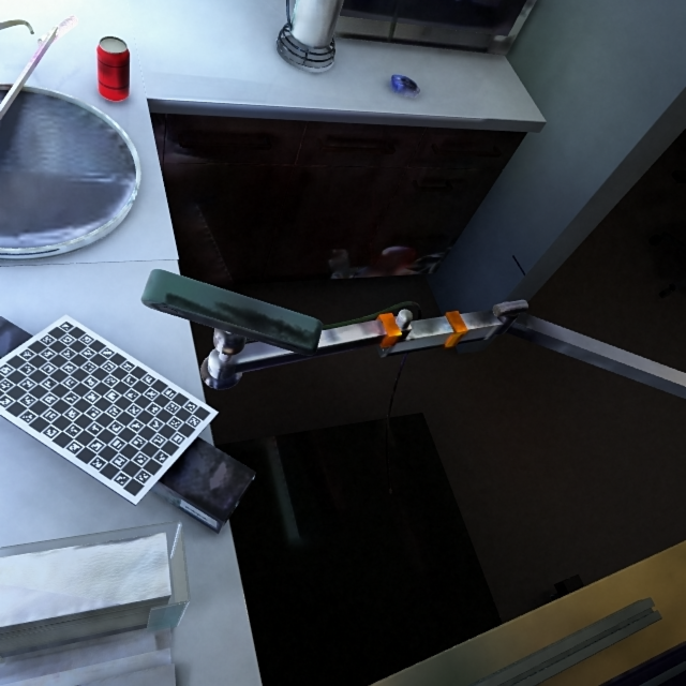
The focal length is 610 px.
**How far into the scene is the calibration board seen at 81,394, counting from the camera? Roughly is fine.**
The camera sees the calibration board seen at 81,394 at a depth of 3 feet.

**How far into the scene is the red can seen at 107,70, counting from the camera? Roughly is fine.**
The camera sees the red can seen at 107,70 at a depth of 4 feet.

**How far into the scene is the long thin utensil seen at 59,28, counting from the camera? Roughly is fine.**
The camera sees the long thin utensil seen at 59,28 at a depth of 4 feet.

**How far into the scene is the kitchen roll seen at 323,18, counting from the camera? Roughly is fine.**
The camera sees the kitchen roll seen at 323,18 at a depth of 5 feet.

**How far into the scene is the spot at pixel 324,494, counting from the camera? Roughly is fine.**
The camera sees the spot at pixel 324,494 at a depth of 6 feet.

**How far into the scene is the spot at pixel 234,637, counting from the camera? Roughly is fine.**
The camera sees the spot at pixel 234,637 at a depth of 3 feet.

